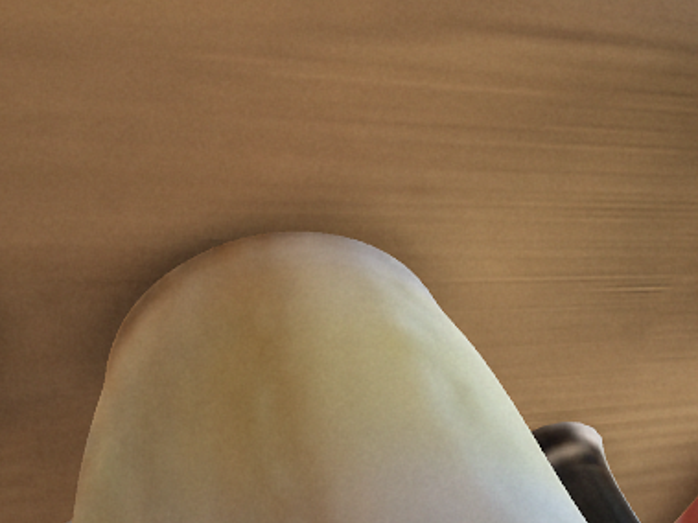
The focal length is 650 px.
Say the depth of the spot at (x=474, y=483). (in mm) Answer in JSON. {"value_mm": 77}
Who's farther from the camera here, the spot at (x=393, y=498) or the spot at (x=367, y=273)? Answer in JSON. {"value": "spot at (x=367, y=273)"}
depth from camera for the spot at (x=466, y=501)
(in mm) Answer in JSON. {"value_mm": 73}
What's the spatial distance between the spot at (x=194, y=431) and the spot at (x=94, y=441)? (in mm) Answer in JSON. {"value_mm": 27}
distance from camera to the spot at (x=94, y=441)? (in mm) Answer in JSON. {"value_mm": 103}
